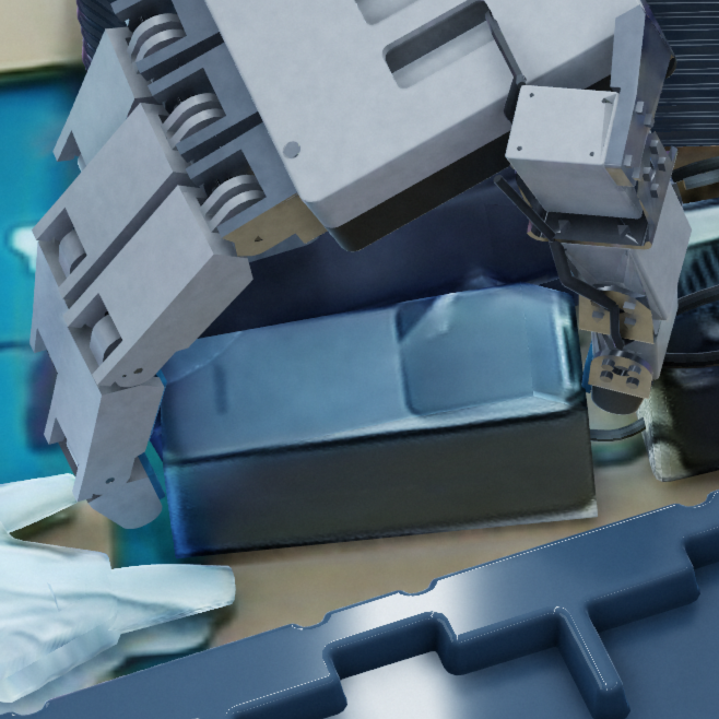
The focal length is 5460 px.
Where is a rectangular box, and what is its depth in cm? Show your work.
Pixel: (510, 431)
Edges: (161, 438), (586, 396)
Size in the image = sqrt((586 - 161)**2 + (438 - 396)**2) = 427 px
True size ~ 13.2 cm
Distance = focal length * true size / size in the image = 5460 * 13.2 / 427 = 168.8 cm
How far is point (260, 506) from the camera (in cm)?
168.7
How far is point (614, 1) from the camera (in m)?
1.568
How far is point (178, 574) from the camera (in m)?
1.669
